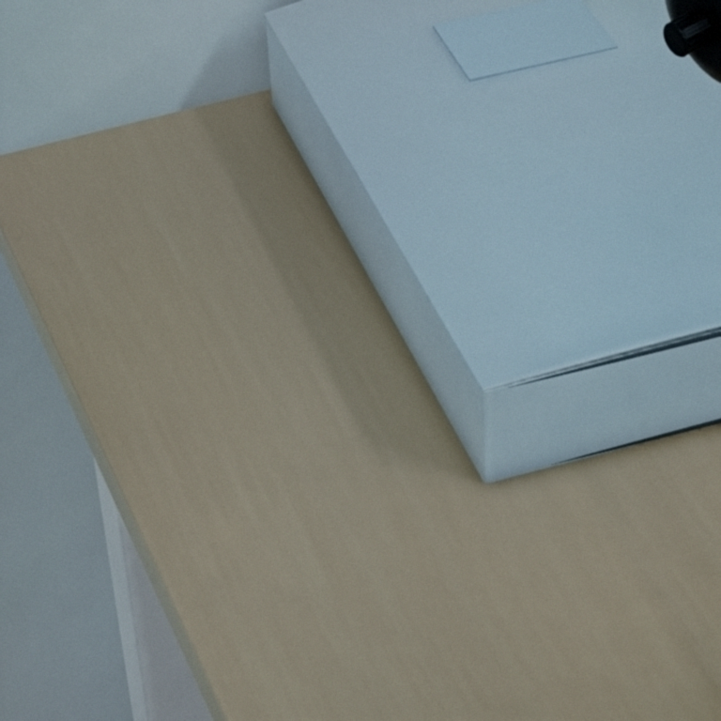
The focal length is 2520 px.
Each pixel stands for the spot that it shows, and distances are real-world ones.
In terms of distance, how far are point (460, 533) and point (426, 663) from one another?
0.078 meters

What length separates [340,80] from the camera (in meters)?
1.270

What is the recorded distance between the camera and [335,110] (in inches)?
49.21

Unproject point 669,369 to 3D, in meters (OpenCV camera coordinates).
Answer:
(0.136, 0.004, 1.110)

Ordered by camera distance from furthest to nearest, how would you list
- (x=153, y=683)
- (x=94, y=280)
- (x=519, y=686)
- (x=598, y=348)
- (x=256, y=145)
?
(x=153, y=683), (x=256, y=145), (x=94, y=280), (x=598, y=348), (x=519, y=686)

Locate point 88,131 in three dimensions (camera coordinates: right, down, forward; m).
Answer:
(-0.147, -0.123, 1.360)

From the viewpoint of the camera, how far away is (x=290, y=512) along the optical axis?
1.109 metres

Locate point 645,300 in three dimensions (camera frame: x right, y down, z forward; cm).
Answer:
(12.6, -2.6, 111.8)

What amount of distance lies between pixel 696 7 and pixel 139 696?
99.0cm

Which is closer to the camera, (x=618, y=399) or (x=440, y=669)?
(x=440, y=669)

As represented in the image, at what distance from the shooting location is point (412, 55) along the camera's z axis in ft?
4.211

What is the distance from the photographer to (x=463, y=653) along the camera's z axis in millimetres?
1038

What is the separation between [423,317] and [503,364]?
7.1 cm

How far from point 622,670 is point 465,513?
0.114 metres

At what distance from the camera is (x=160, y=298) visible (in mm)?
1232

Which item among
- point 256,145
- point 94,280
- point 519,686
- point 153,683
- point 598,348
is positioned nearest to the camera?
point 519,686

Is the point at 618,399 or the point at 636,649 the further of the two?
the point at 618,399

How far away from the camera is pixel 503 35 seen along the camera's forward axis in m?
1.291

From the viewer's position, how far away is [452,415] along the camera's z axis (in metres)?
1.142

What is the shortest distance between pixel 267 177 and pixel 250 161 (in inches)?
0.69

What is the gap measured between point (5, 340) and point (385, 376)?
325mm

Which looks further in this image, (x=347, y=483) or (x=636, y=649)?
(x=347, y=483)

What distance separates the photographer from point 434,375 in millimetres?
1158
